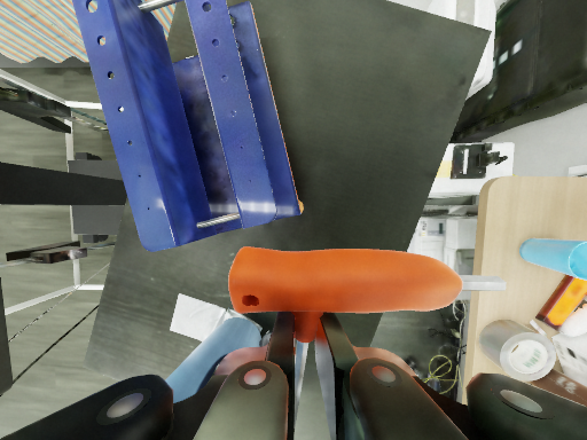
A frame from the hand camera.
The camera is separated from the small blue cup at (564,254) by 0.336 m.
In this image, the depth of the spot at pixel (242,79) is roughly 0.104 m.
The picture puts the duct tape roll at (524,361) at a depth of 0.404 m.
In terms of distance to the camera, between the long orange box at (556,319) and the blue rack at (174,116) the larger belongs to the long orange box.
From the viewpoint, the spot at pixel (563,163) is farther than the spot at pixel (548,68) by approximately 0.121 m.
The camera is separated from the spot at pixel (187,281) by 0.199 m.
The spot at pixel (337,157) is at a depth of 0.182 m.
